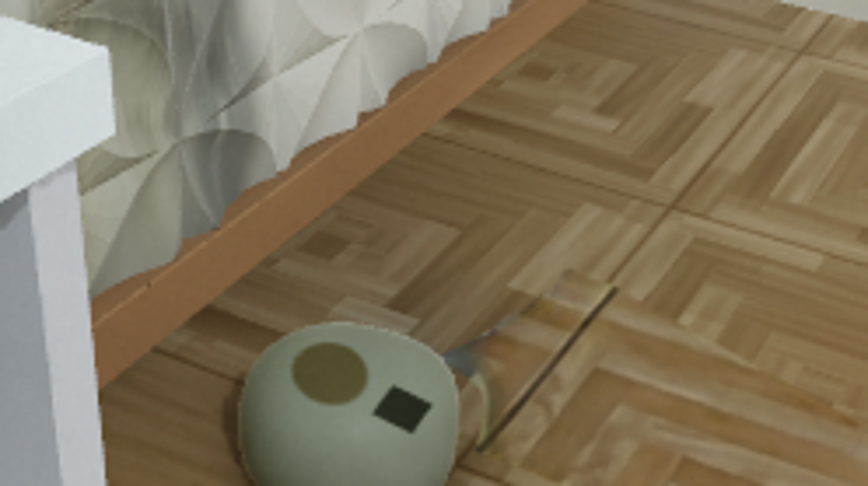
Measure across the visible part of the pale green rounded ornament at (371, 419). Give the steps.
Real size: about 15.5 cm
Edge pixels: (238, 419), (458, 419)
Size in pixels = 458 - 238 = 220 px
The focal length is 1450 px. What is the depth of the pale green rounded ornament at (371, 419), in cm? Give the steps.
Distance from the camera = focal length * real size / size in pixels = 1450 * 15.5 / 220 = 102.2 cm
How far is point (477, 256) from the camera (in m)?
1.32
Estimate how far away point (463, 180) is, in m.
1.44
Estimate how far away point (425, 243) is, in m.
1.34
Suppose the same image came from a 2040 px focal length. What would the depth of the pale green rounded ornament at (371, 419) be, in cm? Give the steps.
Distance from the camera = focal length * real size / size in pixels = 2040 * 15.5 / 220 = 143.7 cm
